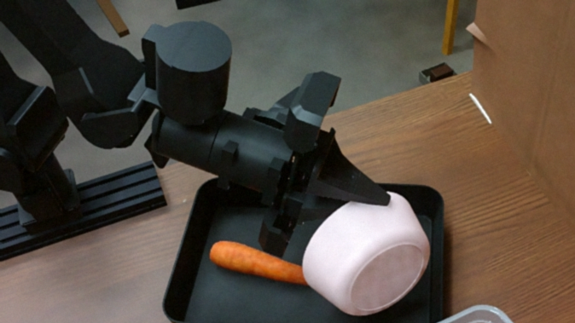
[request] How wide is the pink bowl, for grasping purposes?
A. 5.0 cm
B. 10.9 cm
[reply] B.
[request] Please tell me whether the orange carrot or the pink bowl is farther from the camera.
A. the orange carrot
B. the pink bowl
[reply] A.
